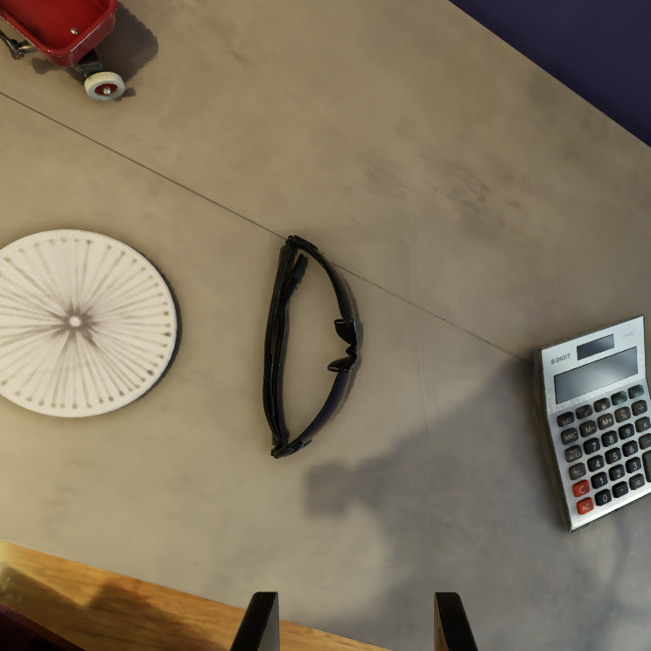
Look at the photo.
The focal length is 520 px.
- the white round disc at x=65, y=312 observed depth: 11.8in.
- pixel x=80, y=240 camera distance: 12.1in.
- the black sunglasses at x=343, y=325 depth (from camera): 12.5in.
- camera-to-grey calculator at x=593, y=479 distance: 14.4in.
- pixel x=82, y=483 vs pixel x=184, y=79 nearer: Pixel x=82, y=483.
- distance the grey calculator at x=593, y=479 to the black sunglasses at x=343, y=325: 8.9in.
